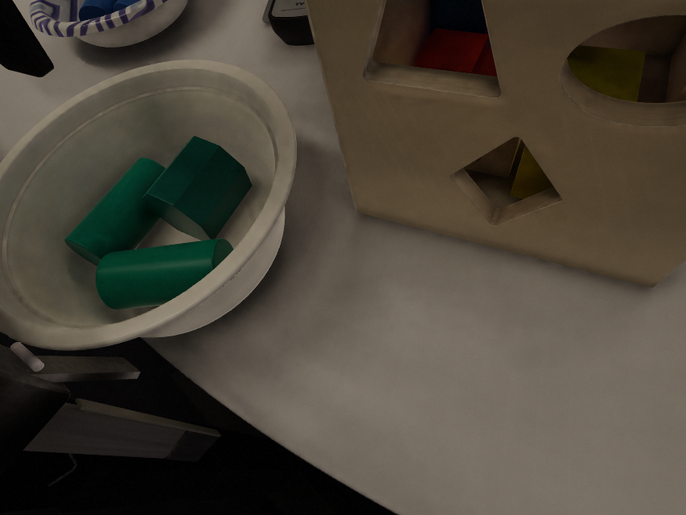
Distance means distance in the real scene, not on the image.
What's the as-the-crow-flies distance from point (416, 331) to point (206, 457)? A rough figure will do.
40 centimetres
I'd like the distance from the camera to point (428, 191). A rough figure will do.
18 centimetres
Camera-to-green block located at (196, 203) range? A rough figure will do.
20 centimetres
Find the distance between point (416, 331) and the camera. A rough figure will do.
19 centimetres
